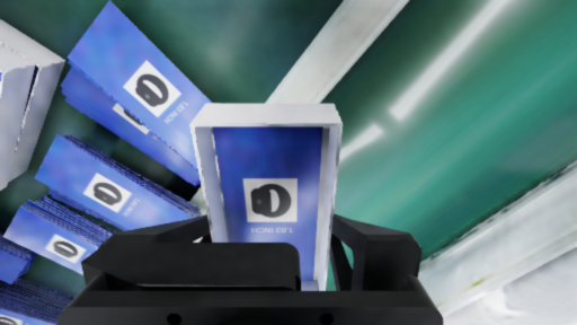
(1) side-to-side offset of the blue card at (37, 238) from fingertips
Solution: 0.269m left
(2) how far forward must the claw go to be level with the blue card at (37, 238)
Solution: ~0.116m
